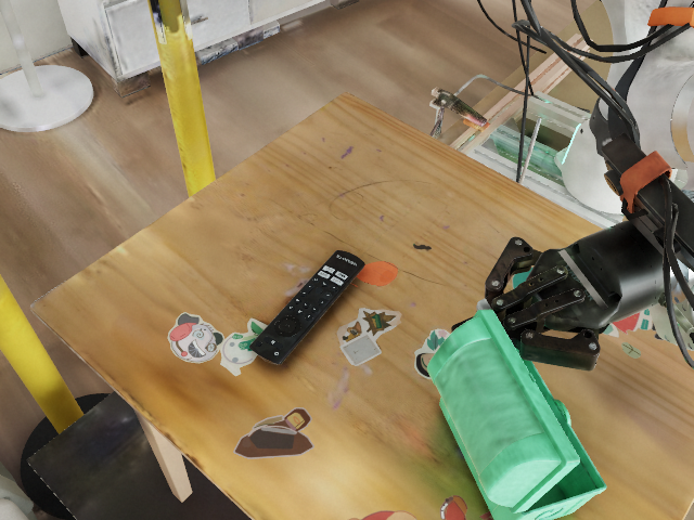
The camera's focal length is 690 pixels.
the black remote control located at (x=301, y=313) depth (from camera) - 689 millimeters
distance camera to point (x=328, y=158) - 867 millimeters
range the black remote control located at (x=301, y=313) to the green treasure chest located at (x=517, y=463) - 291 millimeters
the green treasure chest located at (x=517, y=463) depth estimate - 461 millimeters
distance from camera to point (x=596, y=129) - 999 millimeters
